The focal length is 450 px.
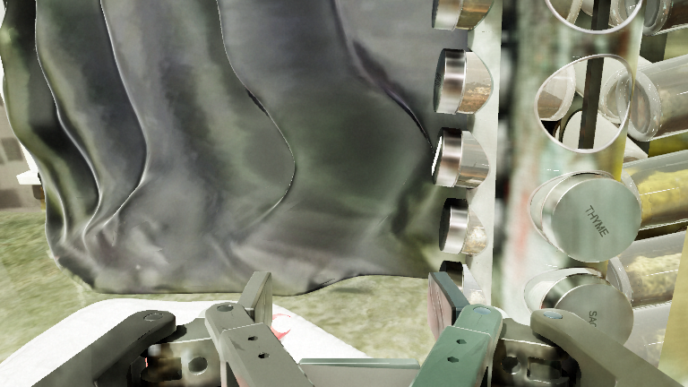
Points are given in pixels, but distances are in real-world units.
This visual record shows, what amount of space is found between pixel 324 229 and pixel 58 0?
0.47 m

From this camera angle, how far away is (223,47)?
0.57 m

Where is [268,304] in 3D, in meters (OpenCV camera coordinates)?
(-0.028, 0.041, 0.167)

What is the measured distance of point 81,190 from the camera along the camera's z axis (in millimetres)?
687

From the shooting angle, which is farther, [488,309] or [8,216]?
[8,216]

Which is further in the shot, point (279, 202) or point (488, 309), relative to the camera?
point (279, 202)

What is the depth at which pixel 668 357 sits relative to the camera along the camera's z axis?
277mm

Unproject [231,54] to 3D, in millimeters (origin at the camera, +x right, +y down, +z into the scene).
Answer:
(-134, -166, 538)

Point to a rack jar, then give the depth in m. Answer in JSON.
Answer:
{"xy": [460, 238], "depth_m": 0.339}

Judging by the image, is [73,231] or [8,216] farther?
[8,216]

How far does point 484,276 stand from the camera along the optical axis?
13.73 inches

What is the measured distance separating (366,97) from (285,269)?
0.752 feet

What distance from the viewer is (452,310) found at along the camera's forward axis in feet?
0.46

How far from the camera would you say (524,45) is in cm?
22.7

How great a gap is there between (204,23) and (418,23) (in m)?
0.27

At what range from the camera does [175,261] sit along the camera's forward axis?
1.812 feet

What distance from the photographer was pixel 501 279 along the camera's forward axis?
288 millimetres

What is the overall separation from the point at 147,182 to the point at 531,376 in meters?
0.58
